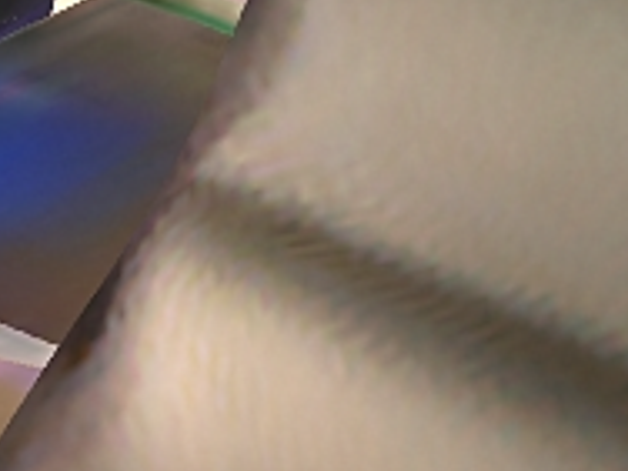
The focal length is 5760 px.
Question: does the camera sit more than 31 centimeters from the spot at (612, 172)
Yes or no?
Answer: Yes

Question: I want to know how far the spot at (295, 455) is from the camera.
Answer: Approx. 55.4 centimeters

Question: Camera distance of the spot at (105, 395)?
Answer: Approx. 57.6 centimeters

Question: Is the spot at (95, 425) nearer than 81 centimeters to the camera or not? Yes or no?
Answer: Yes

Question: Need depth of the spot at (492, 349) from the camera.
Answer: Approx. 53.7 centimeters

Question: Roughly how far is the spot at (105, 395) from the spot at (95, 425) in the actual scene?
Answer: Approx. 0.3 centimeters

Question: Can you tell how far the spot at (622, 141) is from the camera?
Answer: Approx. 53.8 centimeters

